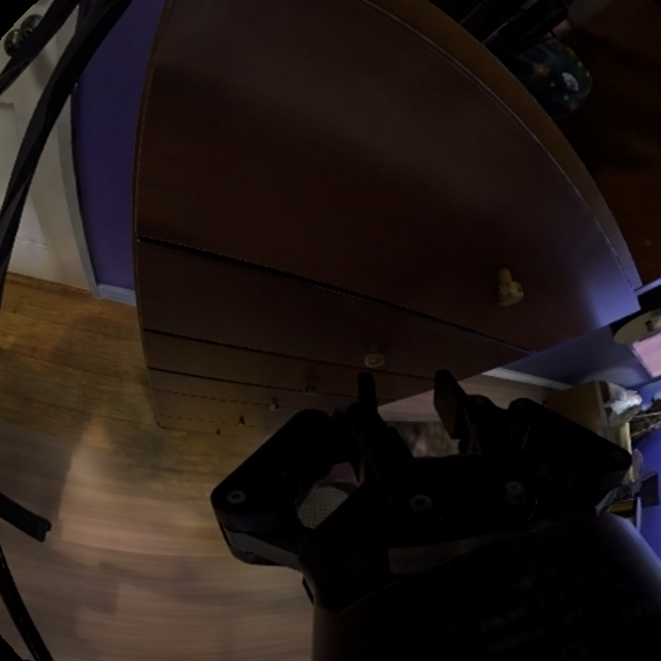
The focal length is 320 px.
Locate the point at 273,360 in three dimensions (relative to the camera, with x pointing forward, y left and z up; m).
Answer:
(0.282, 0.052, -0.027)

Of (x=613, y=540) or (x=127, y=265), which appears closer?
(x=613, y=540)

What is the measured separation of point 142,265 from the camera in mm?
145

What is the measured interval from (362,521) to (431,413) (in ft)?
5.115

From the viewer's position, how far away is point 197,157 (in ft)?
0.299

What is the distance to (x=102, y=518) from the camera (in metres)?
0.679

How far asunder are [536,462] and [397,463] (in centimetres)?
7.4

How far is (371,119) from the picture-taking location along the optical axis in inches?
3.17

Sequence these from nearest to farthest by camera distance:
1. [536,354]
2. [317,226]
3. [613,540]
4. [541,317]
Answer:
[613,540], [317,226], [541,317], [536,354]

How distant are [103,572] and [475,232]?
47.83 inches

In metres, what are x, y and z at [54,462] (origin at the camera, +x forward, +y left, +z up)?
(0.662, 0.879, -0.403)

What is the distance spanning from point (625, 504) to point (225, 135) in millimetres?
667

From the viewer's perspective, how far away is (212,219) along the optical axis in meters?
0.120

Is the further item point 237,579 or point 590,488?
point 237,579

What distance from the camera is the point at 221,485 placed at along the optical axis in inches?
3.06

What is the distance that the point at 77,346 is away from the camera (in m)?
0.834

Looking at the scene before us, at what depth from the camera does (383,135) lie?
86 mm

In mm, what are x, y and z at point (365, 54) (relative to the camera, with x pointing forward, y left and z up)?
(61, -8, 73)

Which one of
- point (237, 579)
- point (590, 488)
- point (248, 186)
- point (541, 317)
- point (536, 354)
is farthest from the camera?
point (536, 354)

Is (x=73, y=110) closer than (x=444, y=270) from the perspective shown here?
No

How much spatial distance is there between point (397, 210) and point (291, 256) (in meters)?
0.055

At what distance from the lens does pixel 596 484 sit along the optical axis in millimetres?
64

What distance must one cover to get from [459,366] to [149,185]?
0.310m
